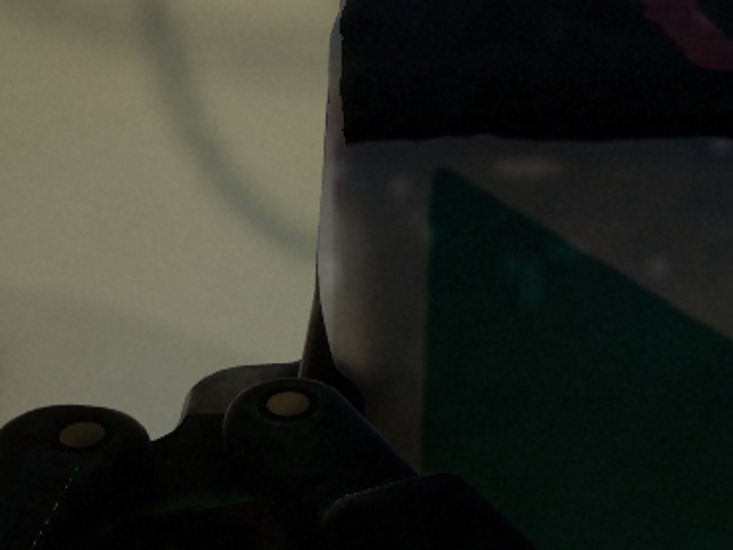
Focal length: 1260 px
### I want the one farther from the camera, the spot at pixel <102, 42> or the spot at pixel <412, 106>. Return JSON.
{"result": "spot at pixel <102, 42>"}

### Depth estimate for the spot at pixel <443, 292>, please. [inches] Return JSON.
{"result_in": 4.9}

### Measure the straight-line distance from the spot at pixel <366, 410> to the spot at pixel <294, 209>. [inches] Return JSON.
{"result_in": 10.0}

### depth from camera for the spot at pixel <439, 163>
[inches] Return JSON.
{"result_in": 4.7}

